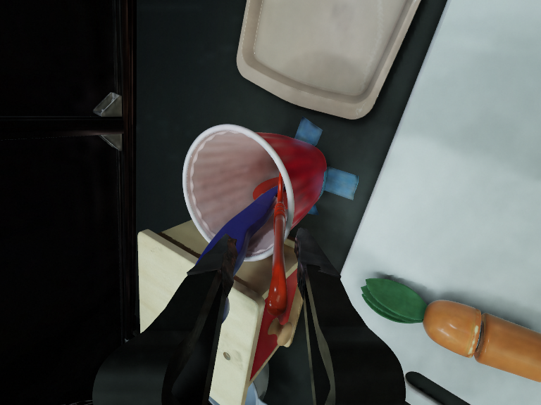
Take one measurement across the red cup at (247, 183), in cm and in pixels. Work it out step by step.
Physical size ~ 15.1 cm
Opposite edges: (183, 190), (349, 173)
Apparent size = sqrt((349 - 183)**2 + (190 - 173)**2) = 167 px
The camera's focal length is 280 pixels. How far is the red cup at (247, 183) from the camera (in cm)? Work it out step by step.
Distance from the camera = focal length * physical size / apparent size = 280 * 15.1 / 167 = 25.3 cm
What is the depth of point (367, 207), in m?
0.26
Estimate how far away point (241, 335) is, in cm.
23.5
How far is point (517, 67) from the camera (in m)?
0.18
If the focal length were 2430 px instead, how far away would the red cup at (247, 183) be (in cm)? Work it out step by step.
Distance from the camera = focal length * physical size / apparent size = 2430 * 15.1 / 167 = 219.7 cm
